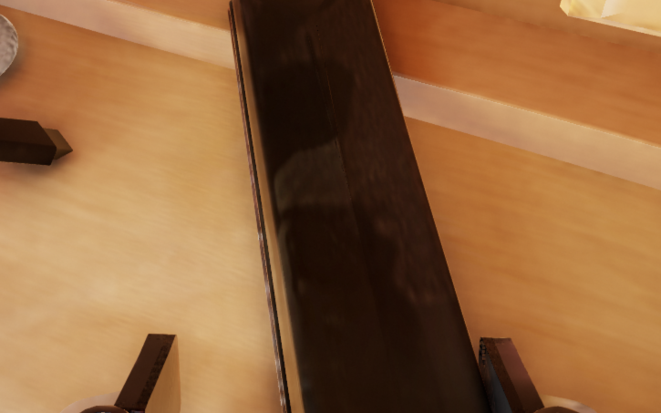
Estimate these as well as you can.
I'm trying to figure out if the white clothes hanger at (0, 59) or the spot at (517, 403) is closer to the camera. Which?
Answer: the spot at (517, 403)
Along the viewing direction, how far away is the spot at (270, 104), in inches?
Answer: about 9.7 inches
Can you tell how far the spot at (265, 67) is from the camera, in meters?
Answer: about 0.256 meters
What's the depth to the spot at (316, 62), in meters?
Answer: about 0.253 meters
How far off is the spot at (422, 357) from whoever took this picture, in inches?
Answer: about 7.7 inches
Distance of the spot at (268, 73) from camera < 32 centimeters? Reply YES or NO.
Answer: YES
